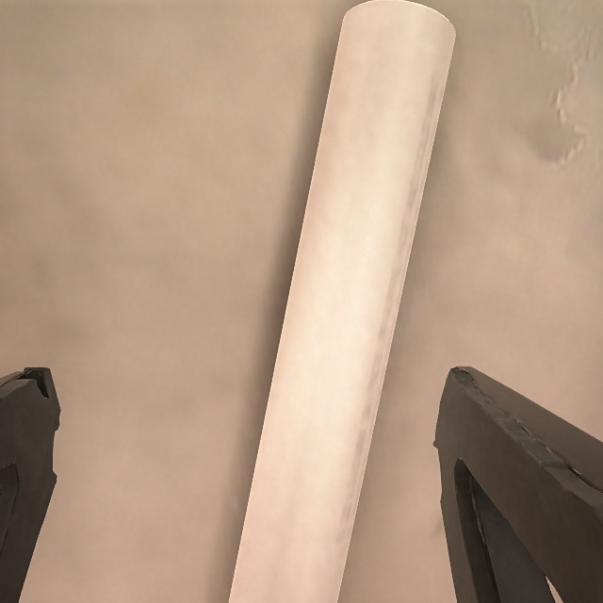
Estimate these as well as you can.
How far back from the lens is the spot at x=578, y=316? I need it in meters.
0.182 meters

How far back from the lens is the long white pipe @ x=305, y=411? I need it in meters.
0.136 meters

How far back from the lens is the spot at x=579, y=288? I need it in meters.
0.181 meters

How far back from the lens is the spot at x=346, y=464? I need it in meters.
0.138 meters

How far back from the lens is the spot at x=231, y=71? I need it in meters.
0.152 meters

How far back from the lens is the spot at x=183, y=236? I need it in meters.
0.154 meters

